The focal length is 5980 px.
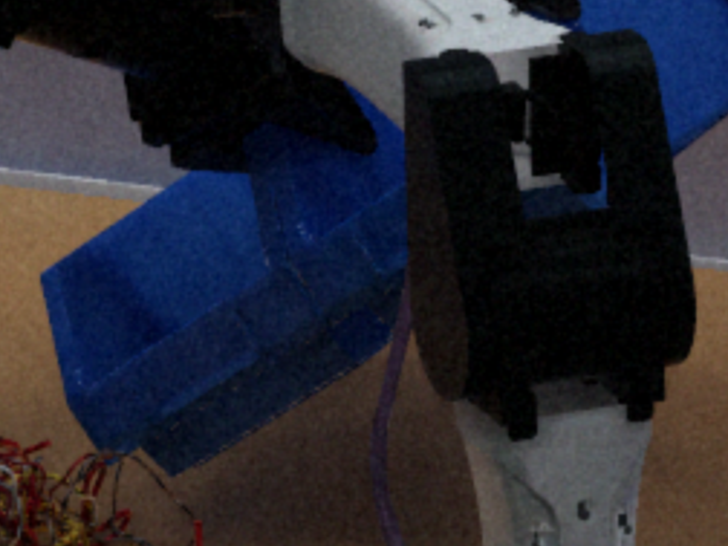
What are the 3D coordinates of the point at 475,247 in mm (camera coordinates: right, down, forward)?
(40, -9, 2173)

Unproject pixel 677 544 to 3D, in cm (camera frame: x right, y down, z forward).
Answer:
(14.6, 12.7, 278.4)

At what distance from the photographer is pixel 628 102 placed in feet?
7.205

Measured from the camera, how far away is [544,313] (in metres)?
2.179

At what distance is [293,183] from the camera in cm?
264.2

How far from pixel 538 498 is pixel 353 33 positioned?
8.50 inches

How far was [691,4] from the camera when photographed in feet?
8.819

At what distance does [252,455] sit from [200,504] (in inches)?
2.02

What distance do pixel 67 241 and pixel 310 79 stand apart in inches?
15.56

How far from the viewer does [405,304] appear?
233.1 cm

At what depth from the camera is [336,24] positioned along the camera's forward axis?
2.324m

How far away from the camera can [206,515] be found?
2798 millimetres

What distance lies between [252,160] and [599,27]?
0.167 meters

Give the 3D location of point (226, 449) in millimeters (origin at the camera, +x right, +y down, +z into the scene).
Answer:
(-62, 80, 2724)

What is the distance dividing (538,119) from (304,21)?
163mm

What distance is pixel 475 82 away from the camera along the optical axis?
218.0 cm

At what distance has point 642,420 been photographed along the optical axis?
220.7cm
